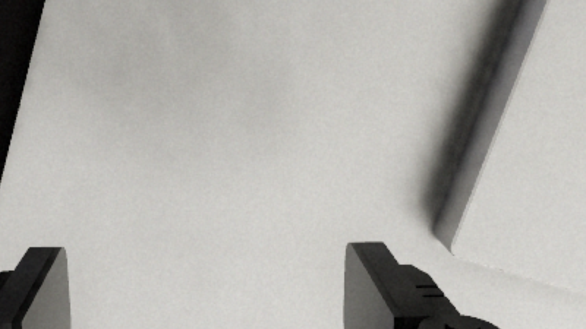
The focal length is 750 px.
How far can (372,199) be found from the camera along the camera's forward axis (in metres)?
0.199

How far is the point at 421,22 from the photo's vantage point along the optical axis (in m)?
0.190

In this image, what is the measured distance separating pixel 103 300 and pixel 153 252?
1.9 centimetres

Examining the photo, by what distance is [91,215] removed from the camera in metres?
0.191

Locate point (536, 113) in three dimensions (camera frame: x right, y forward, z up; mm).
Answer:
(56, 184, 12)

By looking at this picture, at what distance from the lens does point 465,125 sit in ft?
0.646

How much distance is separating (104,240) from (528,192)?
106mm

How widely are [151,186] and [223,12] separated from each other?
48 millimetres

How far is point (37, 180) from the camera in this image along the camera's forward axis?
18.7 centimetres

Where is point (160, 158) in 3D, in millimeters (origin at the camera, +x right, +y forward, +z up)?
(-34, 190, 1)

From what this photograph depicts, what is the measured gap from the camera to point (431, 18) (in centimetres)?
19.0

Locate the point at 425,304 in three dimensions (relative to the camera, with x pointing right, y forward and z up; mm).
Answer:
(21, 123, -22)

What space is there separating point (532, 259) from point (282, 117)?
0.231 feet

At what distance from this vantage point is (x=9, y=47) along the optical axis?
185mm

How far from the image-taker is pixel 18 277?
0.129m

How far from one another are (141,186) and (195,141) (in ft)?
0.061

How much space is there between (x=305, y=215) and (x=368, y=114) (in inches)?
1.21

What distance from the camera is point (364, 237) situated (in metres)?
0.201
